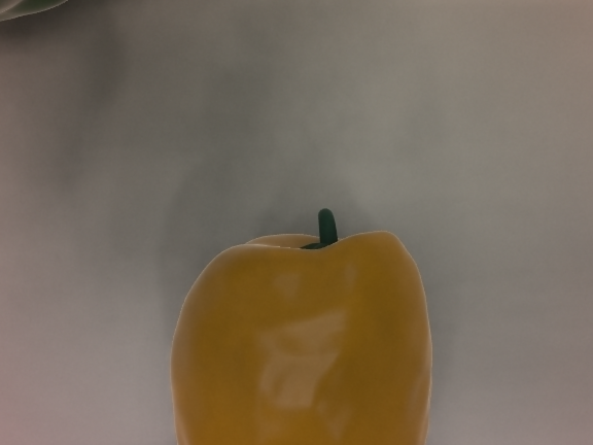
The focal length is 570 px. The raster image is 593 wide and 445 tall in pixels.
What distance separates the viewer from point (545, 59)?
204mm

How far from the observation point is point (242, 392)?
134mm

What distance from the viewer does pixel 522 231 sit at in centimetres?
20.4

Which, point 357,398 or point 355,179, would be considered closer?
point 357,398

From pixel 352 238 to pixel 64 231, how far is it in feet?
0.38

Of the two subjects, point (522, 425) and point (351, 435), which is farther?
point (522, 425)

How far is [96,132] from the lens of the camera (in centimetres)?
20.7

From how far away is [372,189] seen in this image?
0.674 ft

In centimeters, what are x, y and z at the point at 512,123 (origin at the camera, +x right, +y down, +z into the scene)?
(7.8, -3.6, 20.4)

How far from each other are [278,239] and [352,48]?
0.260 ft

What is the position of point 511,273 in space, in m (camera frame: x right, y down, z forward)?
(0.077, 0.018, 0.204)

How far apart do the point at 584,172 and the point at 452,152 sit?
0.05 meters

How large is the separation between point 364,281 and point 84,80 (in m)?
0.13

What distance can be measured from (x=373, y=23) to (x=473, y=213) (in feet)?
0.25

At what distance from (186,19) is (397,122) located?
84mm

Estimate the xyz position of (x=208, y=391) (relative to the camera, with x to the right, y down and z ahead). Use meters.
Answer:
(-0.021, 0.041, 0.138)

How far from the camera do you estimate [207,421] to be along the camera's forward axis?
0.14m

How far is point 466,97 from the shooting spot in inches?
8.05

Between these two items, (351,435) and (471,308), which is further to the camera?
(471,308)

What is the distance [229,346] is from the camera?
135mm

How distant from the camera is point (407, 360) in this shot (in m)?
0.14
